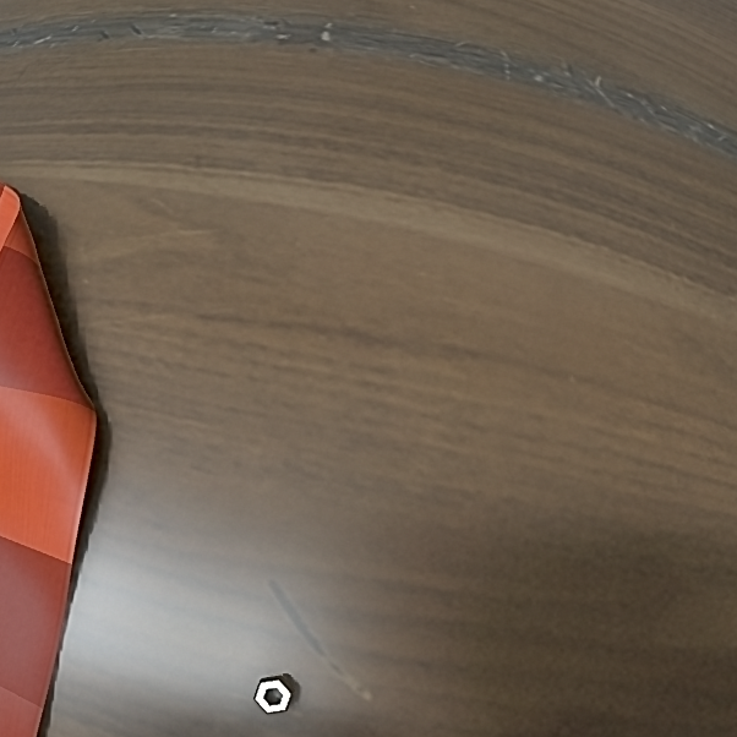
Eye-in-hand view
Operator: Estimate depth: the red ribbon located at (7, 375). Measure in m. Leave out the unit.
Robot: 0.128
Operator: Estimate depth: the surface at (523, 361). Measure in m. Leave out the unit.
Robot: 0.153
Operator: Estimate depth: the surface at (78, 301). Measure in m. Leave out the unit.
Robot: 0.154
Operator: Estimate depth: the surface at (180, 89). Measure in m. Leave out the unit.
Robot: 0.183
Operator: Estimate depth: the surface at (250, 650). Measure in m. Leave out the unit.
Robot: 0.125
